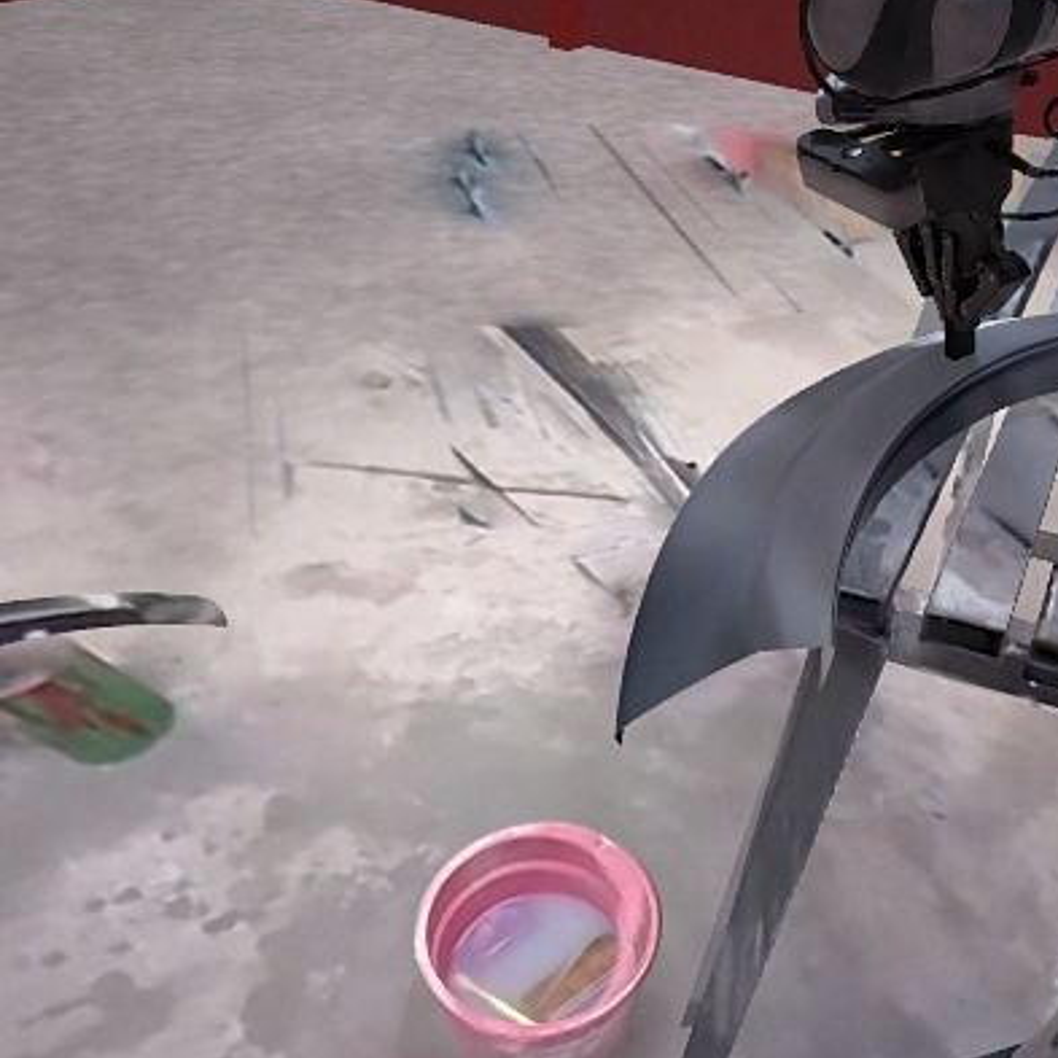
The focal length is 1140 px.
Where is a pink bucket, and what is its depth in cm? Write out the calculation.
Position in the image: (499, 911)
Edges: (417, 915), (635, 997)
Size in the image = √((635 - 417)² + (997 - 915)²) = 233 px
True size ≈ 27.2 cm
Depth = focal length · true size / size in the image = 1140 · 27.2 / 233 = 133.1 cm
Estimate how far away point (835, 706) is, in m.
0.791
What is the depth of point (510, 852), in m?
1.451
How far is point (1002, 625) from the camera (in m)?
0.709
